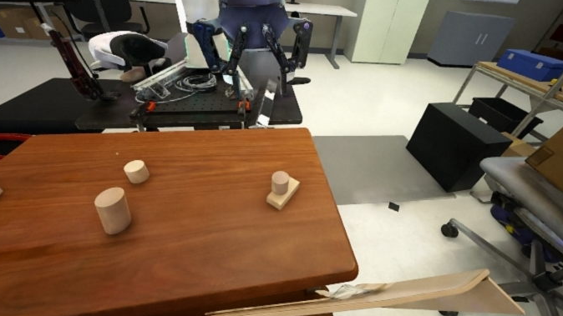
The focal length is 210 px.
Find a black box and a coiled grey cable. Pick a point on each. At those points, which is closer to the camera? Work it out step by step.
Black box: pixel (457, 157), depth ≈ 131.0 cm
Coiled grey cable: pixel (199, 88), depth ≈ 68.7 cm
Compare the depths: 68.7 < 131.0
Answer: coiled grey cable
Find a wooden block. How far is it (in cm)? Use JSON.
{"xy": [281, 201], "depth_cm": 35.2}
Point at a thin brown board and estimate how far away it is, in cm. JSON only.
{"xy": [481, 295], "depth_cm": 16.1}
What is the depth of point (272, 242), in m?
0.312
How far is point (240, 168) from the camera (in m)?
0.423
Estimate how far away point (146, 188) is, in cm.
36.6
